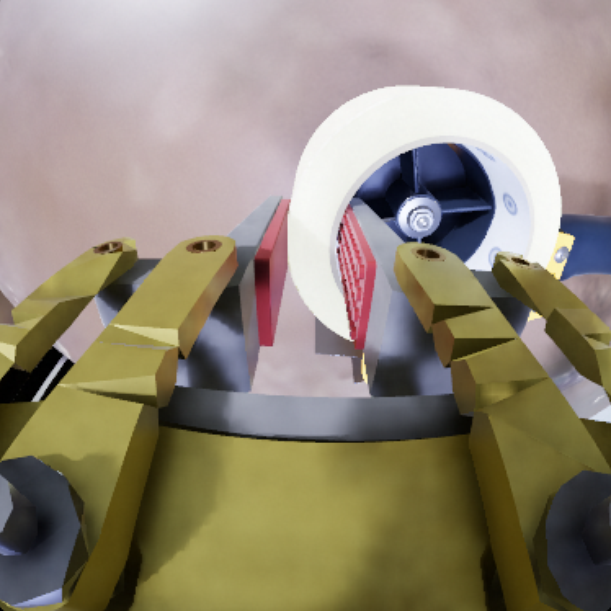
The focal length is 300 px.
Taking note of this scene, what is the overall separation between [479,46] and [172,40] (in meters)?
0.19

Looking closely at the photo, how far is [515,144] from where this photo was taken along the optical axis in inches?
2.78

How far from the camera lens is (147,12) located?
108 millimetres

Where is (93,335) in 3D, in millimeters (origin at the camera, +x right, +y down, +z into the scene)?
(-254, 40, 304)

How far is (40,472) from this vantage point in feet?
0.04

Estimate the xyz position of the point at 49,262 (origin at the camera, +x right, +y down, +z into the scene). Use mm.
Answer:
(-273, -42, 242)

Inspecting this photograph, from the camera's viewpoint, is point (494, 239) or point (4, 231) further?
point (4, 231)

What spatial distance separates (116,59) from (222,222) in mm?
147

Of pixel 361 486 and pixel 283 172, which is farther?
pixel 283 172

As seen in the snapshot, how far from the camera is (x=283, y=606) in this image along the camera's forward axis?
1.2cm

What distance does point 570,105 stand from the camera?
0.12m

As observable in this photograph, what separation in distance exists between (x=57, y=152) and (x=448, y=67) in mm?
293

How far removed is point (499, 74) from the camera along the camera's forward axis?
11.8 centimetres

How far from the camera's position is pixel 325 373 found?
0.956 ft

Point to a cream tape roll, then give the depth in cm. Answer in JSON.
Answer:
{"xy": [316, 188], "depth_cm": 8.6}

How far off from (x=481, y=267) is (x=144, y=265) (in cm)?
13.4

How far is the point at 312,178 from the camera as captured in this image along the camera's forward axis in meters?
0.08

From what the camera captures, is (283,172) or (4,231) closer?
(283,172)
